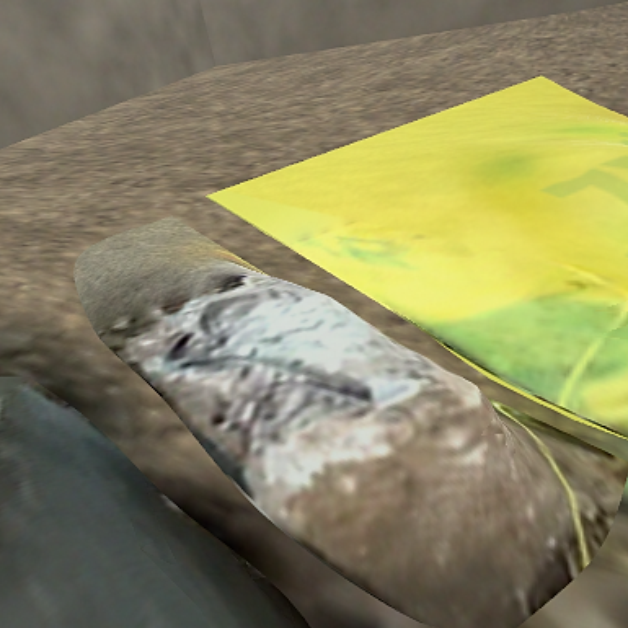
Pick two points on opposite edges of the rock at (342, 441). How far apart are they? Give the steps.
True size ≈ 52.3 cm
Opposite edges: (78, 296), (580, 573)
Size in the image = √((580 − 78)² + (573 − 296)²) = 573 px
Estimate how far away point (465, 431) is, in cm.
27.9
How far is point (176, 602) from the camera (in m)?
0.235
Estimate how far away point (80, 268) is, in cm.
57.2
